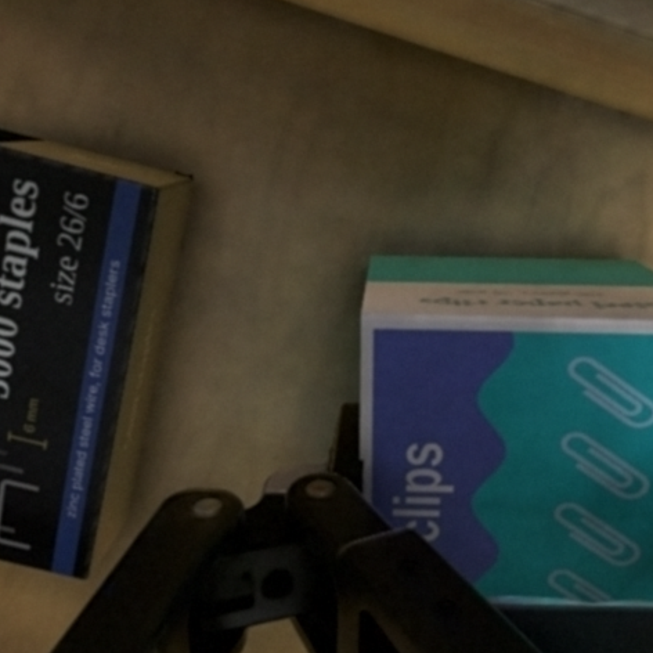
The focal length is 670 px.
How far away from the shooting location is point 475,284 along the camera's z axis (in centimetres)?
14.5

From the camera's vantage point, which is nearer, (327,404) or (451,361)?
(451,361)

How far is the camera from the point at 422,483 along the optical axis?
0.433 feet

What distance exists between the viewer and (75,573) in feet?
0.62

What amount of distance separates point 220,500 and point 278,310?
0.08 m

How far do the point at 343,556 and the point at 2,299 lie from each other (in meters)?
0.12

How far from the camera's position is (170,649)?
0.300ft

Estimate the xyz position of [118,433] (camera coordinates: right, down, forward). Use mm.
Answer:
(-53, 28, 180)

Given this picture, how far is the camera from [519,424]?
0.13 meters

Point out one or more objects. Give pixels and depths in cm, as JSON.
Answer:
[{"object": "black box", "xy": [20, 453], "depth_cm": 18.0}]

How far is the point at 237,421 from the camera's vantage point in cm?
20.5

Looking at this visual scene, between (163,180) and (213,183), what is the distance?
0.063 feet

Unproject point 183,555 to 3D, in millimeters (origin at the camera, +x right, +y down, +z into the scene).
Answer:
(-20, 33, 101)

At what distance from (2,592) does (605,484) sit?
19.7cm

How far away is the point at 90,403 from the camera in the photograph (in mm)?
174

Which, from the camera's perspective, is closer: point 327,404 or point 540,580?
point 540,580

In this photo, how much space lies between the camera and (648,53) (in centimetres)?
9.8
